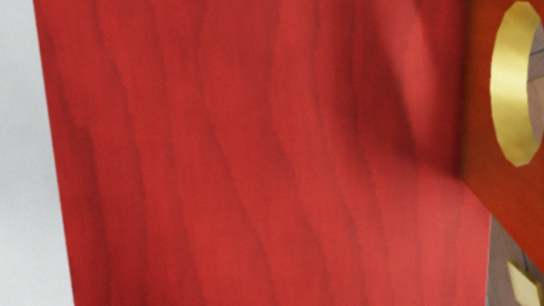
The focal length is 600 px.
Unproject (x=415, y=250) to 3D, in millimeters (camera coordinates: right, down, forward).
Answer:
(15, 10, 63)

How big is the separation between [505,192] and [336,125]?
0.060 feet

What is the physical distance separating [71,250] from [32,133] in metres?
0.24

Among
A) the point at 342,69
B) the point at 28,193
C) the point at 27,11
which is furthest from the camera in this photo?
the point at 28,193

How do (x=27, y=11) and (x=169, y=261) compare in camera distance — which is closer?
(x=169, y=261)

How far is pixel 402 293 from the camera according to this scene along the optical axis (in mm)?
65

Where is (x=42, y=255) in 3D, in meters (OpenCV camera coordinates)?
(-0.116, 0.052, 0.306)

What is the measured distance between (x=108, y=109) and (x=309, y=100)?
2.0cm

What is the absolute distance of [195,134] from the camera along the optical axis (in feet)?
0.20

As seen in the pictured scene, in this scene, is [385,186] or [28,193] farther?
[28,193]

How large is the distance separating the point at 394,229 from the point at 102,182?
3.1 cm

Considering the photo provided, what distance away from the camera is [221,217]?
0.06 metres

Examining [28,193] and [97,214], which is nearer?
[97,214]

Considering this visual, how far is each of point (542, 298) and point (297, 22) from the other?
0.25 m

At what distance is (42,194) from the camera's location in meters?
0.30

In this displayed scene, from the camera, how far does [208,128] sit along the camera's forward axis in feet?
0.20

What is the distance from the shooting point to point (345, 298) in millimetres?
65

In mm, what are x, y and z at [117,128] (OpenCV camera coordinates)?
(-16, -2, 61)

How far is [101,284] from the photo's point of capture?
0.07 metres

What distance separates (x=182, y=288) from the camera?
0.214 feet

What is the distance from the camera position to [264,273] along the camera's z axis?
6.5 cm

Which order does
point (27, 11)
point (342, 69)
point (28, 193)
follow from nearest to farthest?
point (342, 69) < point (27, 11) < point (28, 193)

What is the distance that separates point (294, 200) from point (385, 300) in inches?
0.59
